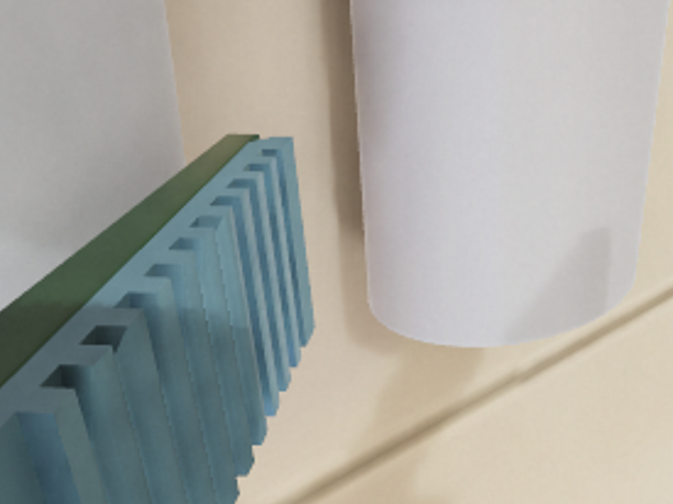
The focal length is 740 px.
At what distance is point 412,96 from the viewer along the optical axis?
10.3 centimetres

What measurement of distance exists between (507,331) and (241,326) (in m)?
0.060

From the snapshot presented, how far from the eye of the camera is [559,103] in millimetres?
100

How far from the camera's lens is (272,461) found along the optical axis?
15.7 centimetres

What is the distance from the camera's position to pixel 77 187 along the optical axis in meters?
0.076

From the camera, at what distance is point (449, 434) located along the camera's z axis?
18.1 centimetres

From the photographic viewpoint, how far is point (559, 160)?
10.4 cm

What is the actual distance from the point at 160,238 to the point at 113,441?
0.017m

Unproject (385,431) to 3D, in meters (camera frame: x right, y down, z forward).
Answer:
(0.012, 0.040, 0.170)

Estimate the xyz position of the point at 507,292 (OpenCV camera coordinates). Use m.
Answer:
(0.027, 0.006, 0.113)

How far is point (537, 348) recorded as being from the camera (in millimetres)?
185

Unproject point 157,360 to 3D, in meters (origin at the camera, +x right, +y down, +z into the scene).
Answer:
(-0.012, 0.007, 0.055)

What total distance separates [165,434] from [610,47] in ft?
0.259

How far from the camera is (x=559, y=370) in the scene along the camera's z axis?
193 millimetres

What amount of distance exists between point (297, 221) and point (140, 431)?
3.5 centimetres

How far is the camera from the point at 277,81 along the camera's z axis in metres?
0.126
